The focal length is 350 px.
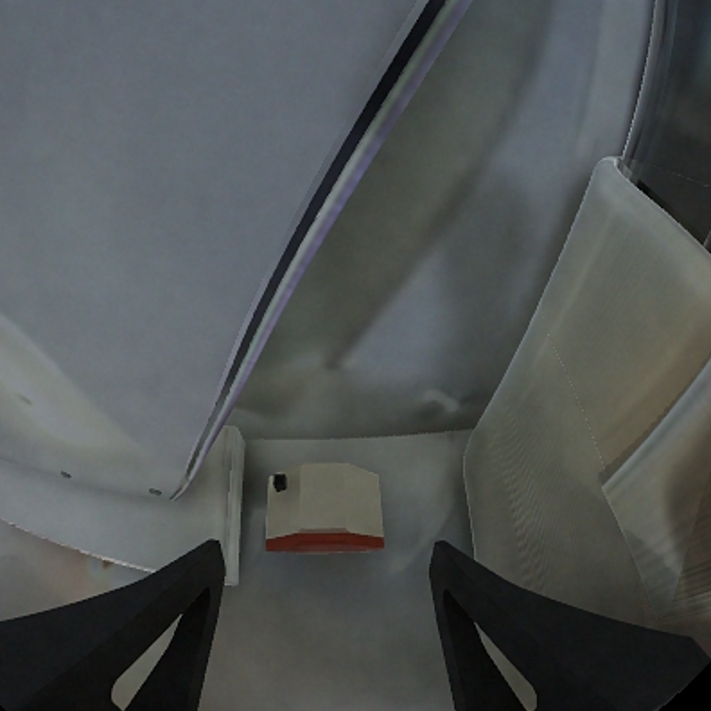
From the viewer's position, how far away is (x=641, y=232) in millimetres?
50

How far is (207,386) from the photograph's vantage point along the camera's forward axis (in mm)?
65

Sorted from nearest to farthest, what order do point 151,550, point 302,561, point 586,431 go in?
point 586,431 → point 151,550 → point 302,561

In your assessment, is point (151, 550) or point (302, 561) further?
point (302, 561)

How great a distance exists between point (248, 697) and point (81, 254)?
17.1cm

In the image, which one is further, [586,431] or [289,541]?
[289,541]

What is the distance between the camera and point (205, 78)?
0.082 feet

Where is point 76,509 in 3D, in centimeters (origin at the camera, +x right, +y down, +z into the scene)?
(-13.0, 7.9, 12.2)

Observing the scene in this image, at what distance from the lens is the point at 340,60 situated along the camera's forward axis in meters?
0.025

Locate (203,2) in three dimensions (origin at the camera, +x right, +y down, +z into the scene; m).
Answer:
(-0.014, -0.033, 0.019)

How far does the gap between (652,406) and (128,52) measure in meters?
0.093

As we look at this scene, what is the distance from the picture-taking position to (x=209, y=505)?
13.5cm

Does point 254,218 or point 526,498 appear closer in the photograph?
point 254,218

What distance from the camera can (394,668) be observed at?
0.360 ft

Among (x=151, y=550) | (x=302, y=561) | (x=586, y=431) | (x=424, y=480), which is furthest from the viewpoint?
(x=424, y=480)

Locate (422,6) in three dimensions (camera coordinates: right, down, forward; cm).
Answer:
(0.7, -3.2, 2.1)

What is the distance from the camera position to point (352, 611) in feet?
0.417

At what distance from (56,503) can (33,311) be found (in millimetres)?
141

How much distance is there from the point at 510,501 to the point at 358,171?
0.113 metres

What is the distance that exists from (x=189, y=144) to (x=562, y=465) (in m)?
0.101

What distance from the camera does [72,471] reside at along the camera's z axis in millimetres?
116

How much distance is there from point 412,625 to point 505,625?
0.102m

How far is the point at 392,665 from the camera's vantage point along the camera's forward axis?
0.364 feet
